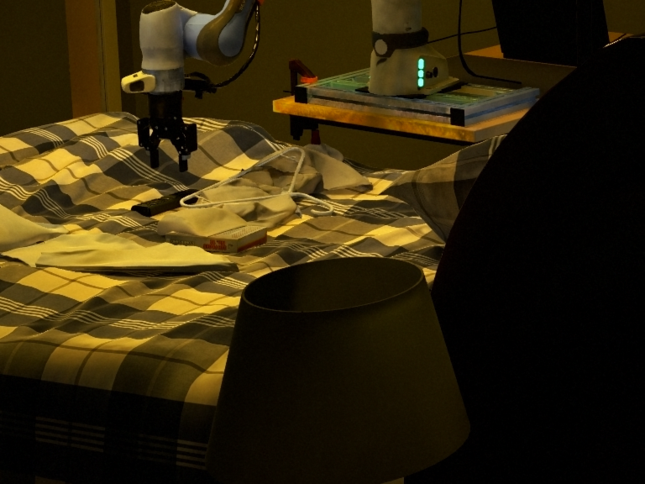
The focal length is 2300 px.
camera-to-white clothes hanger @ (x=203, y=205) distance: 464 centimetres.
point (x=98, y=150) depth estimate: 512 centimetres.
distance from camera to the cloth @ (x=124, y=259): 429 centimetres.
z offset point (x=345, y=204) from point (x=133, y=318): 83 centimetres.
